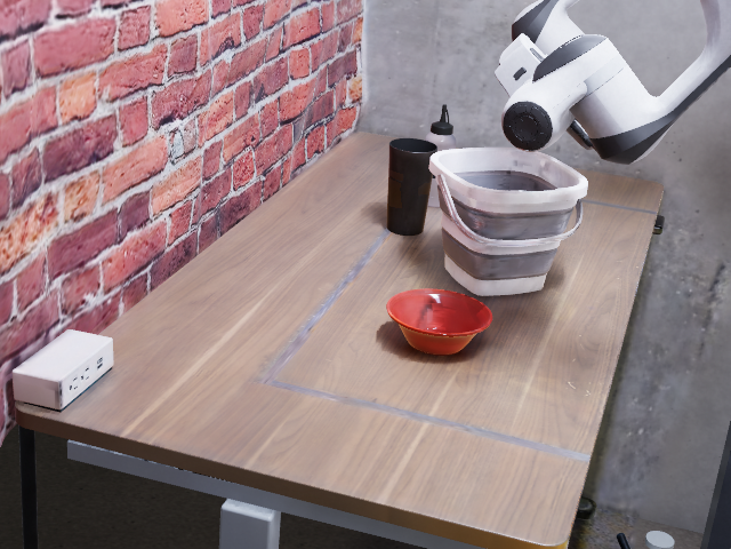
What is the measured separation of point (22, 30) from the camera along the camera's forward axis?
1.421 m

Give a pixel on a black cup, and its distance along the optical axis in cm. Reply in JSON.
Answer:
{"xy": [408, 198], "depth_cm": 217.1}

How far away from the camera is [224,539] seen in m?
1.459

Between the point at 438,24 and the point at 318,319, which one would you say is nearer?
the point at 318,319

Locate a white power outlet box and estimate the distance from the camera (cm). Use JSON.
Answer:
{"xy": [88, 351], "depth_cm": 157.7}

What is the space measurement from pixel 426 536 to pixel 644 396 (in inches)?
61.56

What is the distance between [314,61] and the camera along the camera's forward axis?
2.450 meters

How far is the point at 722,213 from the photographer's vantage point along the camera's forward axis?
263.3 centimetres

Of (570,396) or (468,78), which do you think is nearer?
(570,396)

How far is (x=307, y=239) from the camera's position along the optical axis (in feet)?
7.051

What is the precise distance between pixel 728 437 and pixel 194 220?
1135 mm

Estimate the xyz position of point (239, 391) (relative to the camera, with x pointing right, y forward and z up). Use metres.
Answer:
(-0.173, 1.608, -0.161)

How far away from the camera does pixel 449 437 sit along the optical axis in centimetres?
154.3

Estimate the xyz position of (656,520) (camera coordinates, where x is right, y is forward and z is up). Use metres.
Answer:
(0.730, 2.938, -0.618)

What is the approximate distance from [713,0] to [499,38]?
1.213 metres

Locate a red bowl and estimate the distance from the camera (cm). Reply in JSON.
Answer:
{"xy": [449, 324], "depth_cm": 183.3}

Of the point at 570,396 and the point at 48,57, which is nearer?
the point at 48,57

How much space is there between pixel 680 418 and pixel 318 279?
123.7 centimetres

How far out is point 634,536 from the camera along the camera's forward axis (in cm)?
287.3

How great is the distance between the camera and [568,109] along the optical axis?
1.539 metres
